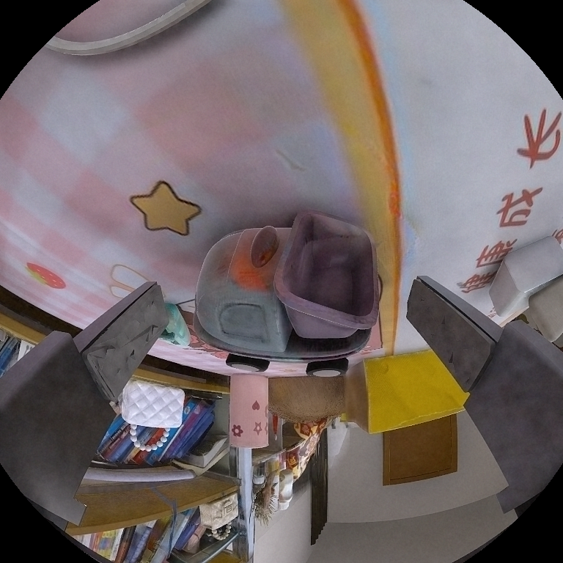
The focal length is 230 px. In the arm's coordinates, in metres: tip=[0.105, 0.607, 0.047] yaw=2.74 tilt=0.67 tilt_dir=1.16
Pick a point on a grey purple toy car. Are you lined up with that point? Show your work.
Grey purple toy car: at (315, 269)
Going straight down, the gripper lands at: (286, 248)
Offset right in the image ≈ 0.010 m
Offset up in the image ≈ -0.003 m
Image right, in the arm's axes = (cos(yaw), sin(yaw)) = (cos(2.74), sin(2.74)) = (-0.920, 0.391)
Image up, in the arm's axes = (-sin(yaw), cos(yaw)) = (-0.391, -0.920)
Move = offset right · image right + offset up · image up = 0.010 · (-0.920, 0.391) + (-0.003) · (-0.391, -0.920) = (-0.008, 0.007) m
Goal = tip + move = (0.105, 0.607) + (-0.008, 0.007) = (0.097, 0.614) m
Length of the move = √((-0.008)² + 0.007²) = 0.011 m
Lined up (within 0.02 m)? 0.011 < 0.02, so yes
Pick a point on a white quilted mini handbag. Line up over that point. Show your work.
White quilted mini handbag: at (166, 399)
Going straight down, the gripper lands at: (286, 248)
Offset right in the image ≈ -0.221 m
Offset up in the image ≈ -0.338 m
Image right, in the arm's axes = (cos(yaw), sin(yaw)) = (cos(2.74), sin(2.74)) = (-0.920, 0.391)
Image up, in the arm's axes = (-sin(yaw), cos(yaw)) = (-0.391, -0.920)
Move = offset right · image right + offset up · image up = -0.221 · (-0.920, 0.391) + (-0.338) · (-0.391, -0.920) = (0.335, 0.225) m
Goal = tip + move = (0.105, 0.607) + (0.335, 0.225) = (0.440, 0.832) m
Length of the move = √(0.335² + 0.225²) = 0.404 m
Lined up to begin with (within 0.02 m)? 0.404 ≥ 0.02, so no
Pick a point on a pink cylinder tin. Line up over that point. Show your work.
Pink cylinder tin: at (253, 413)
Going straight down, the gripper lands at: (286, 248)
Offset right in the image ≈ -0.069 m
Offset up in the image ≈ -0.419 m
Image right, in the arm's axes = (cos(yaw), sin(yaw)) = (cos(2.74), sin(2.74)) = (-0.920, 0.391)
Image up, in the arm's axes = (-sin(yaw), cos(yaw)) = (-0.391, -0.920)
Move = offset right · image right + offset up · image up = -0.069 · (-0.920, 0.391) + (-0.419) · (-0.391, -0.920) = (0.227, 0.359) m
Goal = tip + move = (0.105, 0.607) + (0.227, 0.359) = (0.332, 0.966) m
Length of the move = √(0.227² + 0.359²) = 0.425 m
Lined up to begin with (within 0.02 m)? 0.425 ≥ 0.02, so no
